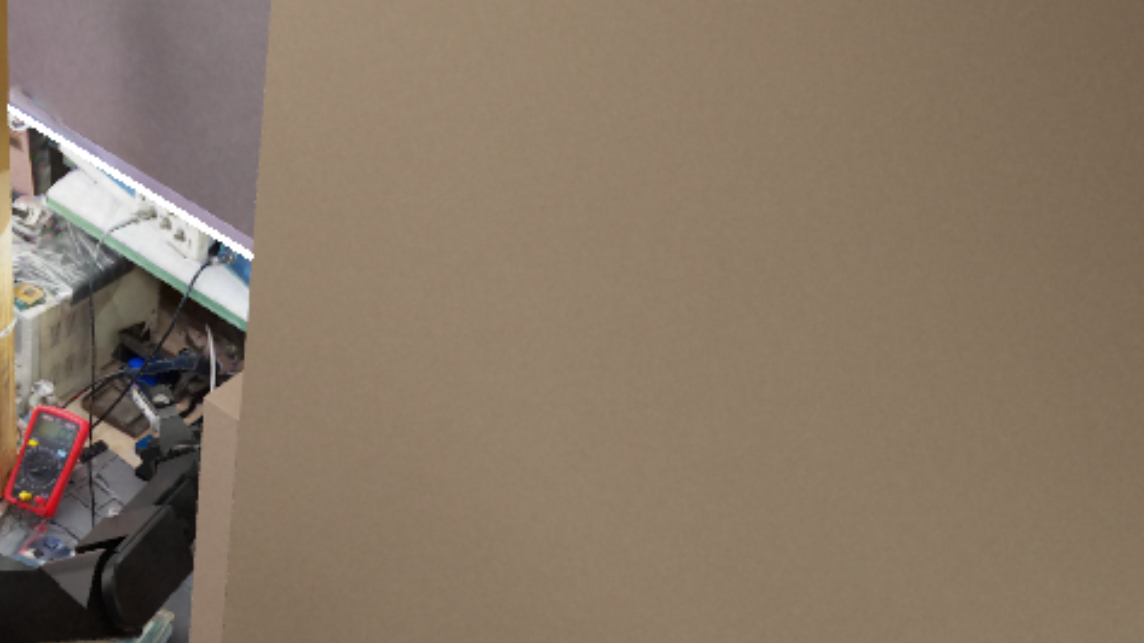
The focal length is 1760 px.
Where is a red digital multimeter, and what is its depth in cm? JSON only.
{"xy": [47, 438], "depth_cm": 228.4}
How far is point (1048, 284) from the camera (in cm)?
91.7
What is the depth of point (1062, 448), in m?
0.947
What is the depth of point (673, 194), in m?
1.056
